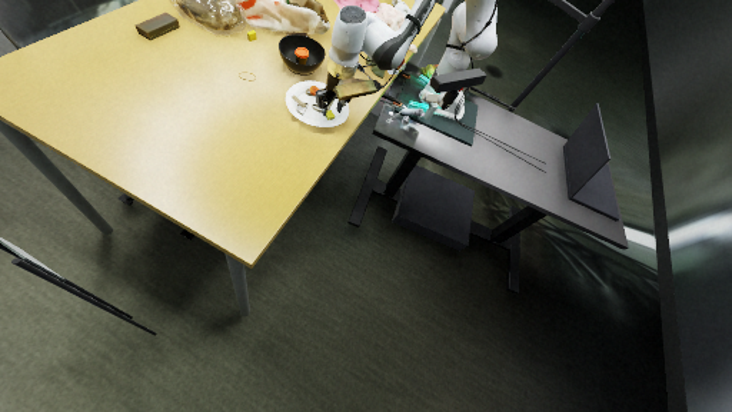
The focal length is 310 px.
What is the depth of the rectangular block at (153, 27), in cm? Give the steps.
Real size ≈ 13.5 cm
Edge pixels: (139, 34), (176, 18)
Size in the image = √((176 − 139)² + (34 − 18)²) = 40 px
Distance = focal length × real size / size in the image = 310 × 13.5 / 40 = 104.6 cm
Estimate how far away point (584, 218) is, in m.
1.374
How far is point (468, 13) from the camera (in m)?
1.068
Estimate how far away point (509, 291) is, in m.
1.923
